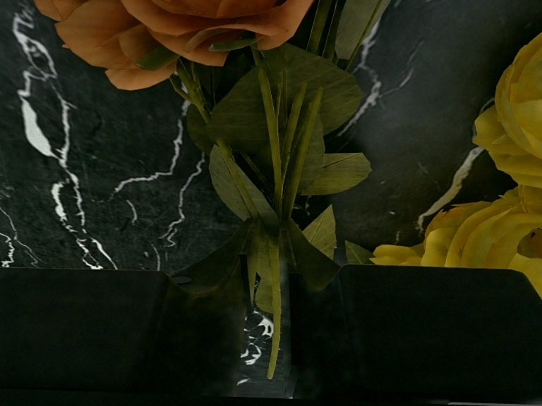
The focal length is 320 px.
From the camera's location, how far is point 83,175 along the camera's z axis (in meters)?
0.16

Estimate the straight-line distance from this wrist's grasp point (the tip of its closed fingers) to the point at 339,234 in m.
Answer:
0.06

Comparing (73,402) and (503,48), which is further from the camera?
(503,48)

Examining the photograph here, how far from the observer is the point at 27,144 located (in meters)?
0.15

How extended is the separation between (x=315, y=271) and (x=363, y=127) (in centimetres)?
8.3

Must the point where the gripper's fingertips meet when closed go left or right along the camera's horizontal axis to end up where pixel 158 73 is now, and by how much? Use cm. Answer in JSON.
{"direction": "left", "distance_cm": 3.1}

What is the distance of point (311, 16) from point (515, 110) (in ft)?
0.24

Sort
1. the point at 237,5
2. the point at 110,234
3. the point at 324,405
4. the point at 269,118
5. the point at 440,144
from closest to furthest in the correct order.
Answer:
the point at 324,405 < the point at 237,5 < the point at 269,118 < the point at 440,144 < the point at 110,234

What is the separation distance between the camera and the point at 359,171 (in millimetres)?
147

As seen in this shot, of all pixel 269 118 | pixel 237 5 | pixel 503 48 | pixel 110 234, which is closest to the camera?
pixel 237 5

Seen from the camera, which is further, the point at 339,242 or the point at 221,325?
the point at 339,242

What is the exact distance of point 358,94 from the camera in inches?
4.10

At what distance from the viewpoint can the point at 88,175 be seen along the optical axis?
0.526 feet

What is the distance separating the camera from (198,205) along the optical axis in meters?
0.17

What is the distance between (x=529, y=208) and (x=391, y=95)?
72 mm

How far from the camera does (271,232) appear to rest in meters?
0.14

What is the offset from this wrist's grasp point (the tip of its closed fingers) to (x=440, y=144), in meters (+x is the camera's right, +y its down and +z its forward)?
(0.077, -0.031, 0.004)

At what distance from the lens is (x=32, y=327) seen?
32 mm

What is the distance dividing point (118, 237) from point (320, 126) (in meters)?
0.14

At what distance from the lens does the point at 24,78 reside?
13.0 centimetres

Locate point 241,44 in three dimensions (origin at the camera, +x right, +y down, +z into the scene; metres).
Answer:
(-0.006, -0.031, 0.062)

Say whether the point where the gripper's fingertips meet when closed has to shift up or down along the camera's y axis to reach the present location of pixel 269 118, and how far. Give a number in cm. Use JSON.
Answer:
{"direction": "up", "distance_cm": 3.0}

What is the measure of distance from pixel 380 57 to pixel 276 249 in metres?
0.09

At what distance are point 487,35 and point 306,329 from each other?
12.4 cm

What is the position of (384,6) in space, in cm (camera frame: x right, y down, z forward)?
(3.5, -6.1, 10.0)

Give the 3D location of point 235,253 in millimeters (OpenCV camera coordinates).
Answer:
(-11, 15, 97)

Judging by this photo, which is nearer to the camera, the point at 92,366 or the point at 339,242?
the point at 92,366
